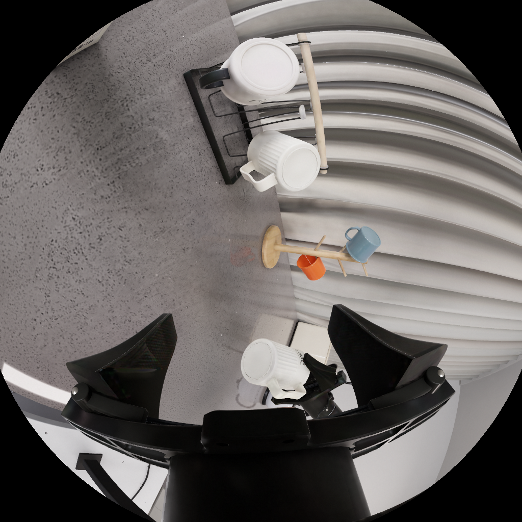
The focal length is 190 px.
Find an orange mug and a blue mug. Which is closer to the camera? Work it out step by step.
Orange mug: at (314, 268), depth ≈ 54.4 cm
Blue mug: at (361, 252), depth ≈ 42.8 cm
Compare the depths: 42.8 < 54.4
Closer: blue mug
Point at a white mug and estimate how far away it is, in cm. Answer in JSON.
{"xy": [277, 370], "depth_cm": 24.7}
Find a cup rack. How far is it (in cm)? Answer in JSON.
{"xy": [319, 131], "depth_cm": 25.0}
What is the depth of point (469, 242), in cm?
37.1
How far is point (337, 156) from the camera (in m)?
0.401
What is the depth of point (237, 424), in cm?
2.5
